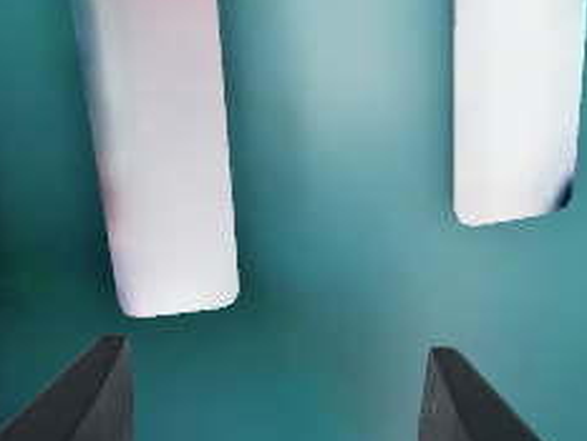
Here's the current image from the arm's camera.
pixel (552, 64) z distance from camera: 14 cm
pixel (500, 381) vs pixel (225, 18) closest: pixel (225, 18)
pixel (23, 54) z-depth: 13 cm
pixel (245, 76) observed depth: 14 cm
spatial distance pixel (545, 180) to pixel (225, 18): 6 cm
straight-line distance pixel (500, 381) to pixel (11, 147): 10 cm
